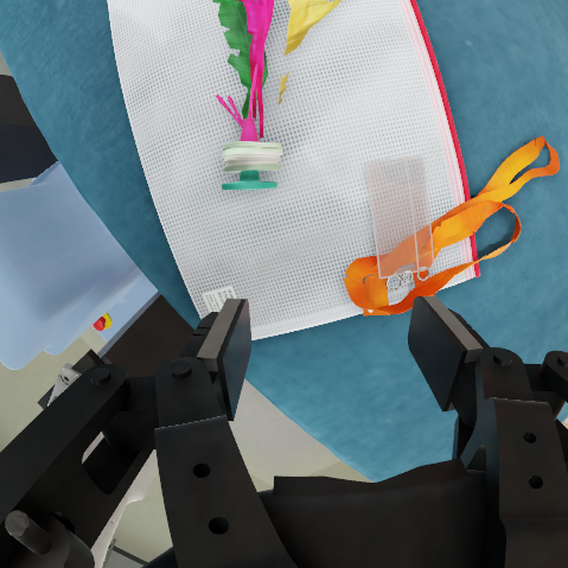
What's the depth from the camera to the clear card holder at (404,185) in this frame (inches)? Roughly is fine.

About 8 inches.

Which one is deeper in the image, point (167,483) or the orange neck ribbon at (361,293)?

That would be the orange neck ribbon at (361,293).

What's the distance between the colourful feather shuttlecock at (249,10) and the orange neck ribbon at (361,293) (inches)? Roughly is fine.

It comes to 9 inches.

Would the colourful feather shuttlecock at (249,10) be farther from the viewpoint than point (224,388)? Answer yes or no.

yes

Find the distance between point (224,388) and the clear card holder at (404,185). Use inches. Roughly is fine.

That's roughly 8 inches.

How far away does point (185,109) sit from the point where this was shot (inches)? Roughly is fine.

Close to 8 inches.

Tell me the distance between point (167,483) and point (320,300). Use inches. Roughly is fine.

9 inches or so.

